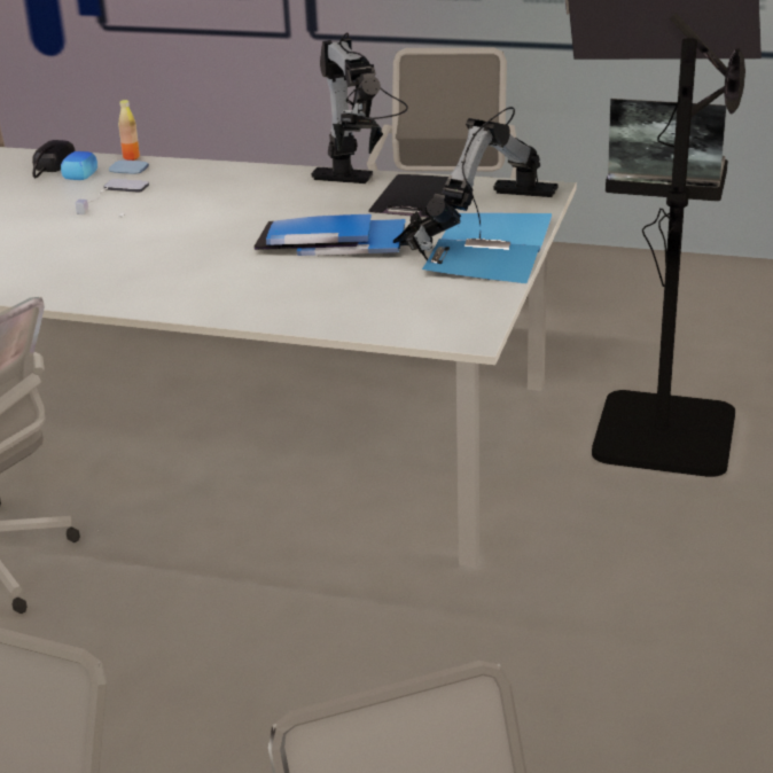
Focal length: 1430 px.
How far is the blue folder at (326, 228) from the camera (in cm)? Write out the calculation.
Physical span ≈ 30.8 cm
Endpoints: (268, 231), (370, 227)
Span in pixels = sqrt((370 - 268)^2 + (231 - 227)^2) = 102 px
Distance from the camera = focal length * physical span / span in pixels = 1430 * 30.8 / 102 = 431.8 cm
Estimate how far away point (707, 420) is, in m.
4.653
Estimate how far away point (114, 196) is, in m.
4.759
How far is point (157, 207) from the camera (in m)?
4.662
